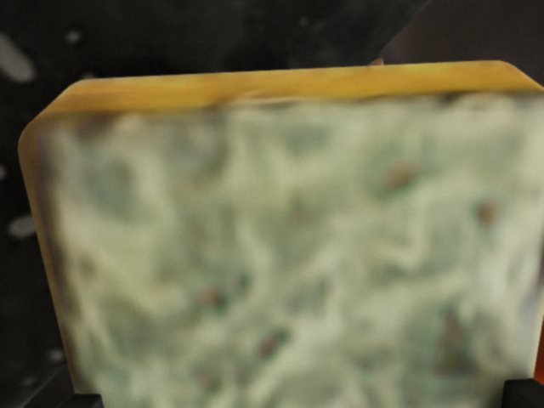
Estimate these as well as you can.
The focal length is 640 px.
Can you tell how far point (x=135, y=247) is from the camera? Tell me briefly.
Depth: 87 millimeters.

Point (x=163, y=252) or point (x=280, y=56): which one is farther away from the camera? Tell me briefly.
Point (x=280, y=56) is deeper.

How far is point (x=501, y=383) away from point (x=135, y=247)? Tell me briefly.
59 millimeters

